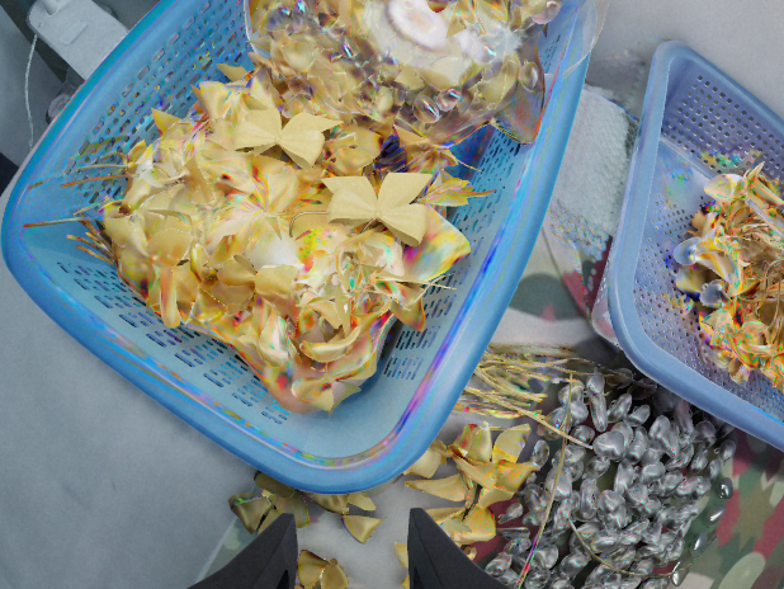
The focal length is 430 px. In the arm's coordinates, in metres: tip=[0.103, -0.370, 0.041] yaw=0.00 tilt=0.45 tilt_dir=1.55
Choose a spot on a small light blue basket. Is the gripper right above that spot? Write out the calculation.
Small light blue basket: at (675, 69)
Going straight down, the gripper lands at: (355, 461)
Offset right in the picture ~ 0.194 m
Offset up in the picture ~ 0.201 m
Picture right, in the arm's axes = (cos(yaw), sin(yaw)) = (cos(0.00), sin(0.00)) = (1.000, 0.000)
Picture up, in the arm's axes = (-sin(yaw), cos(yaw)) = (0.000, 1.000)
Move = offset right * picture right + offset up * picture up = 0.194 * (1.000, 0.000) + 0.201 * (0.000, 1.000) = (0.194, 0.201) m
Target = tip + move = (0.103, -0.370) + (0.194, 0.201) = (0.297, -0.169) m
Distance to move = sqrt(0.194**2 + 0.201**2) = 0.279 m
Lined up (within 0.02 m)? 0.279 >= 0.02, so no
